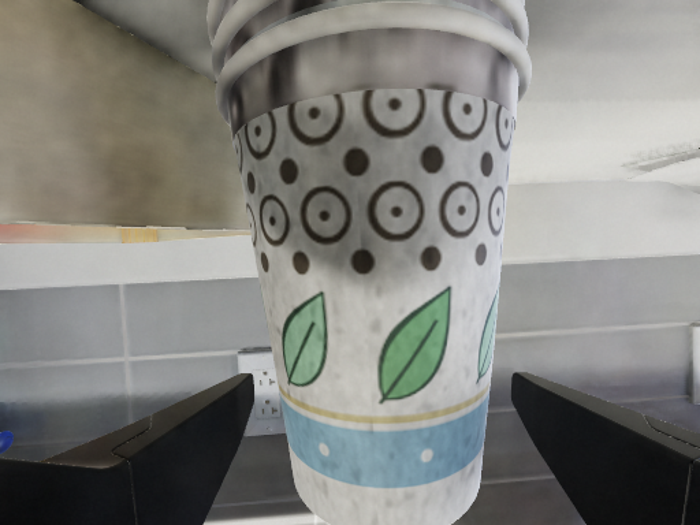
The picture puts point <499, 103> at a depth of 6.8 centimetres.
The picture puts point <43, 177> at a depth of 8.0 centimetres.
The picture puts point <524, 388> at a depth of 9.6 centimetres.
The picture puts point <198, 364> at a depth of 41.2 centimetres.
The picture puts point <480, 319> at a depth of 7.4 centimetres.
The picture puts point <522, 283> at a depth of 43.1 centimetres.
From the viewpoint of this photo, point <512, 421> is 43.9 centimetres away.
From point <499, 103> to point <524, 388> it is 8.1 centimetres.
